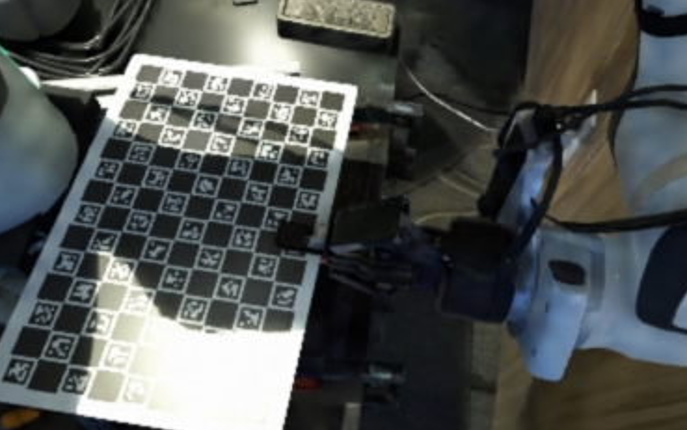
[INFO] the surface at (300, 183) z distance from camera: 45.5 centimetres.
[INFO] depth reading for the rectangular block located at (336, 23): 63.0 centimetres.
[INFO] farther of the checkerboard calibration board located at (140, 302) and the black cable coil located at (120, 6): The black cable coil.
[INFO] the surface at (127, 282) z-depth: 41.7 centimetres.
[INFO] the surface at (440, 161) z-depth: 150.6 centimetres.
